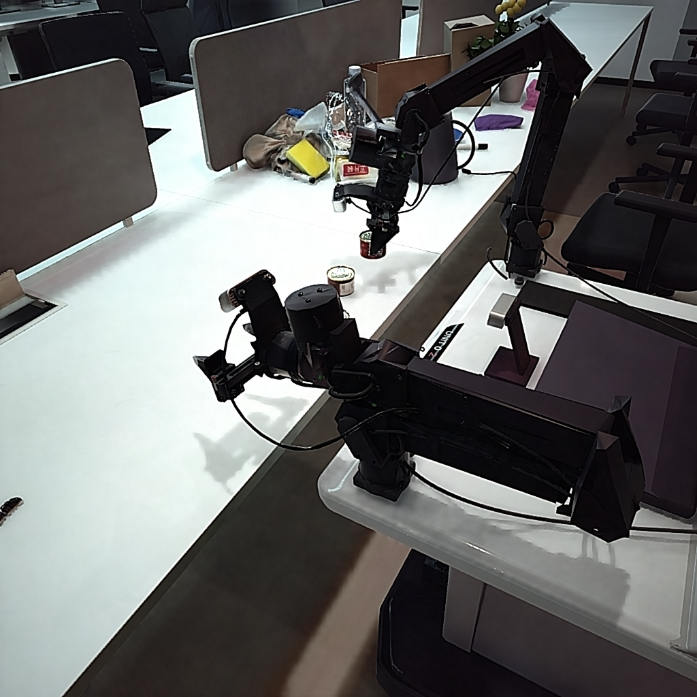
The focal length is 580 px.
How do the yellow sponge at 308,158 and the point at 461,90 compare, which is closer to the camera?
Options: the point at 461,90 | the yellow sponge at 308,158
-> the point at 461,90
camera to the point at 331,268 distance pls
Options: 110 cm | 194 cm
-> 110 cm
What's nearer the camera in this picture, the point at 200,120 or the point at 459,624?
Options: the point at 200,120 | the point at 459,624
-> the point at 459,624
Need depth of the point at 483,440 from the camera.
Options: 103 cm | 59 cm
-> 59 cm
